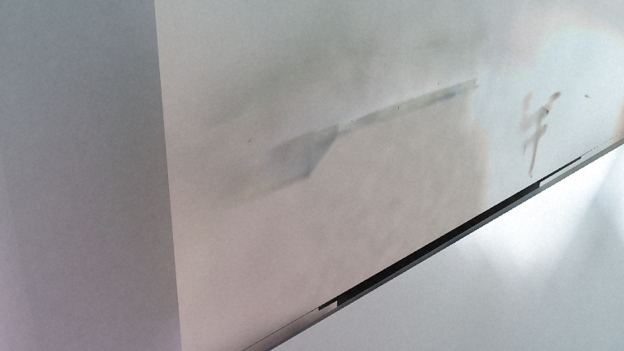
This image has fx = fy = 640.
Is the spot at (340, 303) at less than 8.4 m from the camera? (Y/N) Y.
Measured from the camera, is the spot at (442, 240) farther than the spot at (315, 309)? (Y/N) Y.
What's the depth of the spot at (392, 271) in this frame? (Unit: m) Approx. 3.90 m.
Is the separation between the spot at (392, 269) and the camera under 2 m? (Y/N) N.
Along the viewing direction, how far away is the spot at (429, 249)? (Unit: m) Approx. 4.15 m.
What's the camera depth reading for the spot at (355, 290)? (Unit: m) Approx. 3.68 m.
